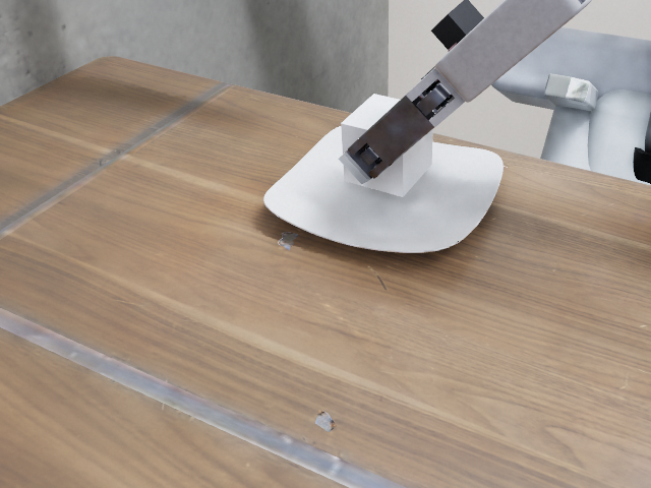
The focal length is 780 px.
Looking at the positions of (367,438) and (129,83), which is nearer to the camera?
(367,438)

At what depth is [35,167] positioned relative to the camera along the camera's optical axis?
2.910ft

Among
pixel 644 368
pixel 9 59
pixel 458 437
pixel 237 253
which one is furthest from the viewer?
pixel 9 59

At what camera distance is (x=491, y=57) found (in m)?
0.571

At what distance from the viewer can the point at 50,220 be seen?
797mm

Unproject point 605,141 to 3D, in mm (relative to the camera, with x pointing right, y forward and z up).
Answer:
(386, 1069, 141)

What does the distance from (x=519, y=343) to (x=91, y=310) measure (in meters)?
0.366

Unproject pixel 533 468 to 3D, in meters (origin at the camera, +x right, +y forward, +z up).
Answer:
(0.141, 0.528, -0.152)

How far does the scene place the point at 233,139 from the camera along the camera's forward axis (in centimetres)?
92.3

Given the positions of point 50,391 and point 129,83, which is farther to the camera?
point 129,83

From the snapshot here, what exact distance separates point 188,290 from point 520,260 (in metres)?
0.303

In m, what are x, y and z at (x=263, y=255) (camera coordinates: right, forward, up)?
(-0.058, 0.734, -0.011)

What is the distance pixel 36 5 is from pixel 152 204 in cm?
40.0

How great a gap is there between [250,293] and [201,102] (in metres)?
0.403

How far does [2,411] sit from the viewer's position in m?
0.588

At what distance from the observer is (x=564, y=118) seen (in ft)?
3.647

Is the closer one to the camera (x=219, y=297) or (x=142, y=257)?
(x=219, y=297)

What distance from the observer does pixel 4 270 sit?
730 mm

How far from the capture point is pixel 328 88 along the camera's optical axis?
1739 mm

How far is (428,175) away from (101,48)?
58.1 centimetres

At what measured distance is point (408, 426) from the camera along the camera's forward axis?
0.561 metres

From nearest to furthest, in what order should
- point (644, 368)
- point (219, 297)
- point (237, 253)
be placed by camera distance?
point (644, 368) → point (219, 297) → point (237, 253)

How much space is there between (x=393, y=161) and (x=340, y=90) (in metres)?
1.159
